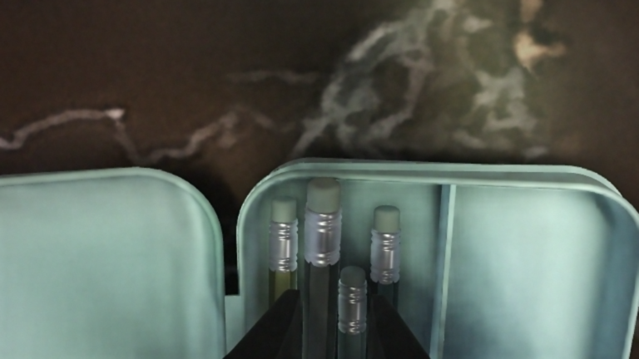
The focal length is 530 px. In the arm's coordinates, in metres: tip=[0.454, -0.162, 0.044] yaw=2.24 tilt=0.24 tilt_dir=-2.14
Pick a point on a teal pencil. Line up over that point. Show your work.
Teal pencil: pixel (349, 301)
Going straight down, the gripper lands at: (342, 277)
Error right in the picture ≈ 0.002 m
Error up in the picture ≈ -0.005 m
Picture right, in the arm's axes = (cos(yaw), sin(yaw)) = (cos(2.24), sin(2.24)) = (-0.620, 0.784)
Picture up, in the arm's axes = (-sin(yaw), cos(yaw)) = (-0.784, -0.620)
Move = error right × picture right + error up × picture up = 0.002 × (-0.620, 0.784) + (-0.005) × (-0.784, -0.620) = (0.003, 0.005) m
Goal = tip + move = (0.454, -0.162) + (0.003, 0.005) = (0.457, -0.157) m
Distance to move = √(0.003² + 0.005²) = 0.006 m
Lined up already (within 0.02 m)? 0.006 < 0.02, so yes
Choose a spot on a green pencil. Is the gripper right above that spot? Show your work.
Green pencil: pixel (383, 263)
Going straight down, the gripper lands at: (342, 277)
Error right in the picture ≈ 0.010 m
Error up in the picture ≈ 0.006 m
Picture right, in the arm's axes = (cos(yaw), sin(yaw)) = (cos(2.24), sin(2.24)) = (-0.620, 0.784)
Picture up, in the arm's axes = (-sin(yaw), cos(yaw)) = (-0.784, -0.620)
Move = error right × picture right + error up × picture up = 0.010 × (-0.620, 0.784) + 0.006 × (-0.784, -0.620) = (-0.011, 0.004) m
Goal = tip + move = (0.454, -0.162) + (-0.011, 0.004) = (0.443, -0.158) m
Distance to move = √((-0.011)² + 0.004²) = 0.012 m
Lined up (within 0.02 m)? 0.012 < 0.02, so yes
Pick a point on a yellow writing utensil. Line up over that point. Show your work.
Yellow writing utensil: pixel (283, 277)
Going straight down, the gripper lands at: (342, 277)
Error right in the picture ≈ -0.015 m
Error up in the picture ≈ -0.001 m
Picture right, in the arm's axes = (cos(yaw), sin(yaw)) = (cos(2.24), sin(2.24)) = (-0.620, 0.784)
Picture up, in the arm's axes = (-sin(yaw), cos(yaw)) = (-0.784, -0.620)
Move = error right × picture right + error up × picture up = -0.015 × (-0.620, 0.784) + (-0.001) × (-0.784, -0.620) = (0.010, -0.011) m
Goal = tip + move = (0.454, -0.162) + (0.010, -0.011) = (0.464, -0.173) m
Distance to move = √(0.010² + (-0.011)²) = 0.015 m
Lined up already (within 0.02 m)? 0.015 < 0.02, so yes
